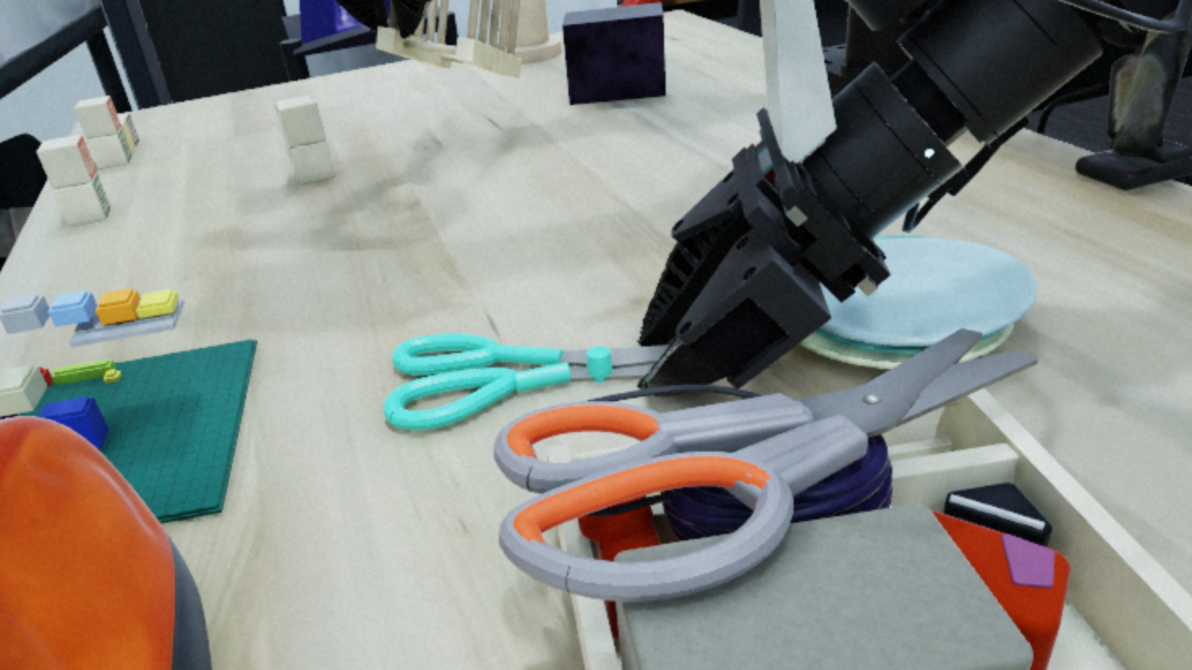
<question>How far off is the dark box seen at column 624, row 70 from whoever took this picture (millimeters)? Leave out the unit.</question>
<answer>850</answer>
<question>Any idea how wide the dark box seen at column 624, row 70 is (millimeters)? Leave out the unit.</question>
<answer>92</answer>
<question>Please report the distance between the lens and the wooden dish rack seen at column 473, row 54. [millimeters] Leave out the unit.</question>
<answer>697</answer>
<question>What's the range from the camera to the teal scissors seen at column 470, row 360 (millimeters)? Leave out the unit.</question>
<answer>472</answer>
